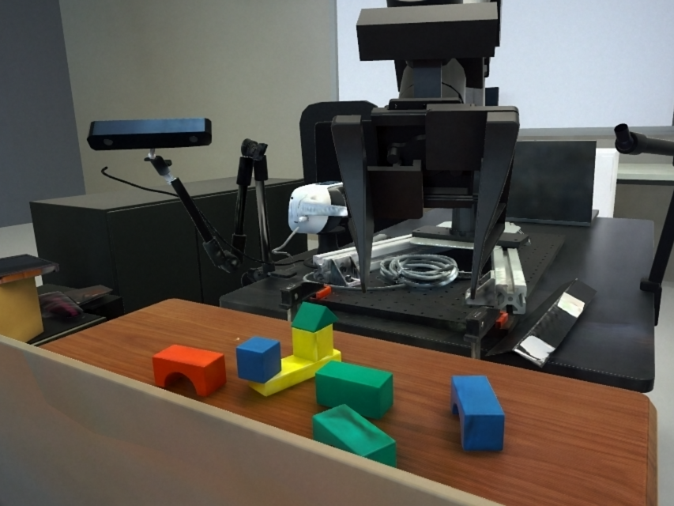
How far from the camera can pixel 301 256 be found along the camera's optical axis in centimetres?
210.1

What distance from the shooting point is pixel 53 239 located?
1.983 meters

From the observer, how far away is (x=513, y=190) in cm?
133.0

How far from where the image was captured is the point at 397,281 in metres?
0.815

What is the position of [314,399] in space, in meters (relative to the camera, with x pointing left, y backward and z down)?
(0.020, -0.451, 0.128)

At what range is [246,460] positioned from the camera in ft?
0.431

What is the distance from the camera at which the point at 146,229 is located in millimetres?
1897

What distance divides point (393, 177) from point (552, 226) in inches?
40.89

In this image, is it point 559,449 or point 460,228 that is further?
point 460,228

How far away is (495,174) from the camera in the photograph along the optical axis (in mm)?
344

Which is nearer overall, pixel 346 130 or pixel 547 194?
pixel 346 130

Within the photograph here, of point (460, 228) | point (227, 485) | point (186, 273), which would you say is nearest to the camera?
point (227, 485)

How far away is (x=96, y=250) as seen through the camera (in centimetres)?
183.8

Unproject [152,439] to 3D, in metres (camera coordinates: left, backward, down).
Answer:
(0.054, -0.154, 0.055)

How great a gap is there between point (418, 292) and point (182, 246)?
4.777 feet

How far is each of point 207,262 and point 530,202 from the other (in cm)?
134.2

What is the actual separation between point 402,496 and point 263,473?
4.0cm

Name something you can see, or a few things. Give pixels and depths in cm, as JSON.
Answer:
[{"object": "blue arch block", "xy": [465, 403], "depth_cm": 37.8}, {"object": "green rectangular block", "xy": [360, 381], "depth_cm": 41.7}, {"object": "coiled grey cable", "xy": [451, 270], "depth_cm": 81.6}]
